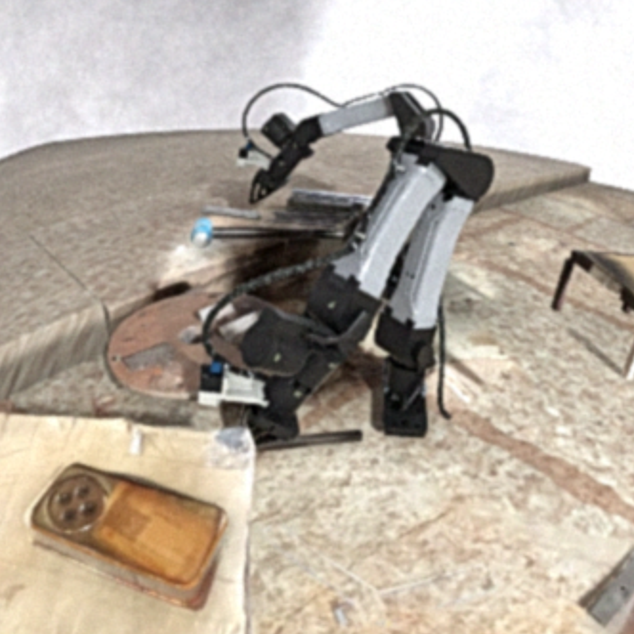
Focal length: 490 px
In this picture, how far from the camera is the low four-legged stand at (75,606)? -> Depth: 29 cm.
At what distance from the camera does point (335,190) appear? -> Approximately 161 cm.
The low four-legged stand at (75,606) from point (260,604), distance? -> ~25 cm
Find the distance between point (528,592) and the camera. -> Depth: 48 cm.
